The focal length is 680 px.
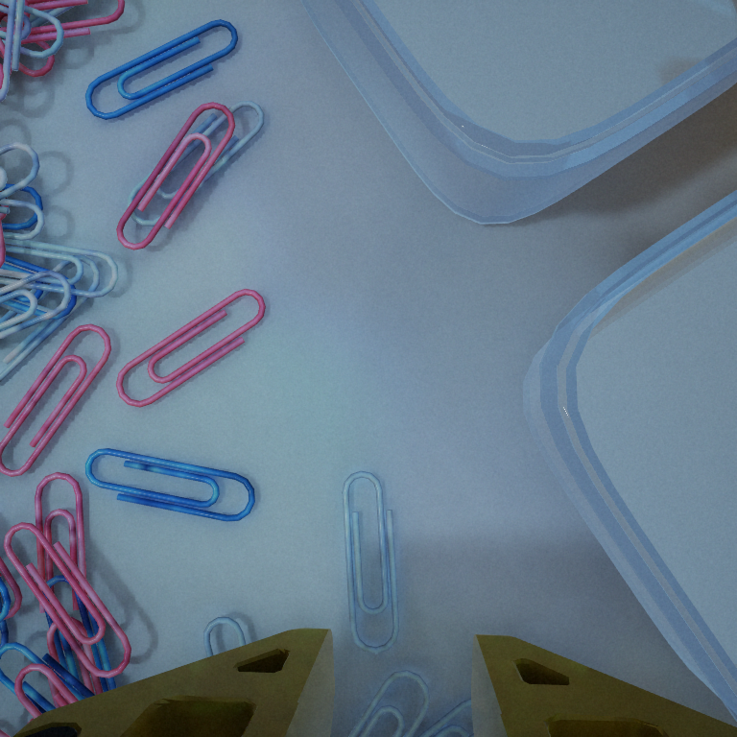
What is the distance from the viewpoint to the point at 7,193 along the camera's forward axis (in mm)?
120

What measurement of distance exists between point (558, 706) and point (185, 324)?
0.086 meters

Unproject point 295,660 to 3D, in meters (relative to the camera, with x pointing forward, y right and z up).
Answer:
(0.080, -0.009, -0.034)

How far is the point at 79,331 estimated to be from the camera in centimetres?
12.3

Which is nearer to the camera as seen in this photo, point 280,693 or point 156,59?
point 280,693

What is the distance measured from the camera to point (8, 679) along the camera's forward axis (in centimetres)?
11.6

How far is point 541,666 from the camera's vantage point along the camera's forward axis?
78 mm

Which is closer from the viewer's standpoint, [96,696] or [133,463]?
[96,696]

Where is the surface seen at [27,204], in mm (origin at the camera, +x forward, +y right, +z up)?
(121, -61, 29)

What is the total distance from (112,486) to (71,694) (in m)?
0.034

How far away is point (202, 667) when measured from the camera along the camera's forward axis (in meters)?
0.078

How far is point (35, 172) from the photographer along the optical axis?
12.1 centimetres

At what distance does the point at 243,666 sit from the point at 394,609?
0.140 feet

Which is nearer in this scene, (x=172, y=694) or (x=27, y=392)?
(x=172, y=694)

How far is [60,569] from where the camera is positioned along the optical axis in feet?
0.381

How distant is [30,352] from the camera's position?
4.86 inches

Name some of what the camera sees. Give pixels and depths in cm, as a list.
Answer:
- paperclip [382,564]: 11.8 cm
- pink clip [225,301]: 12.2 cm
- blue paper clip [214,23]: 12.6 cm

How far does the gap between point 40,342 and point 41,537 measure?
0.114 feet
